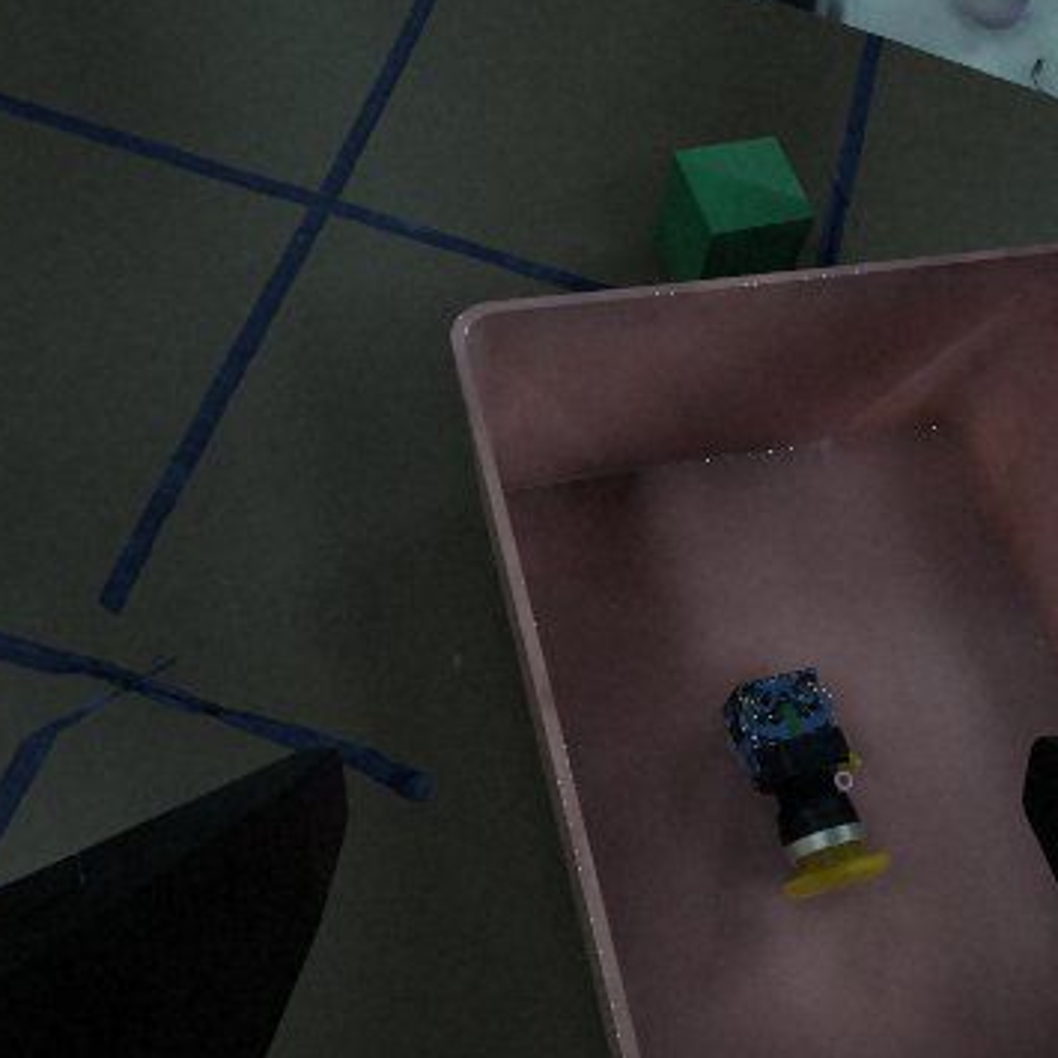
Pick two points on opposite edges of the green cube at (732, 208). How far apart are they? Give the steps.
Actual size: about 6.9 cm
Opposite edges: (658, 217), (806, 201)
Size in pixels = sqrt((806 - 658)^2 + (217 - 201)^2) = 149 px
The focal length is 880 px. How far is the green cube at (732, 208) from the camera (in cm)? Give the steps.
Distance = focal length * actual size / size in pixels = 880 * 6.9 / 149 = 40.8 cm
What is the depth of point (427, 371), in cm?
38.8
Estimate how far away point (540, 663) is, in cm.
24.0
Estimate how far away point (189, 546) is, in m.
0.345
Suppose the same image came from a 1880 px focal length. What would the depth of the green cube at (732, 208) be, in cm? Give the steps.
Distance = focal length * actual size / size in pixels = 1880 * 6.9 / 149 = 87.1 cm
